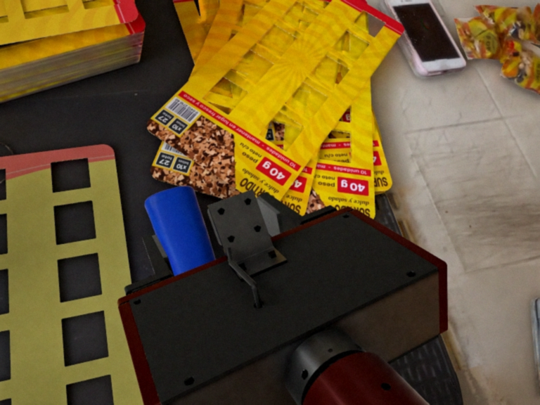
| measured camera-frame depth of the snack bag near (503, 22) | 64.1 cm. |
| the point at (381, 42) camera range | 58.3 cm. |
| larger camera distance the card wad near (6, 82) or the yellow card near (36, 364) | The card wad. |
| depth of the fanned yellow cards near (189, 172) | 46.5 cm. |
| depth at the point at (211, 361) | 18.9 cm. |
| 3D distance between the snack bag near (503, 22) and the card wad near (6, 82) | 63.4 cm. |
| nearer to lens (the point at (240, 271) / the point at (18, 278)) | The point at (240, 271). |
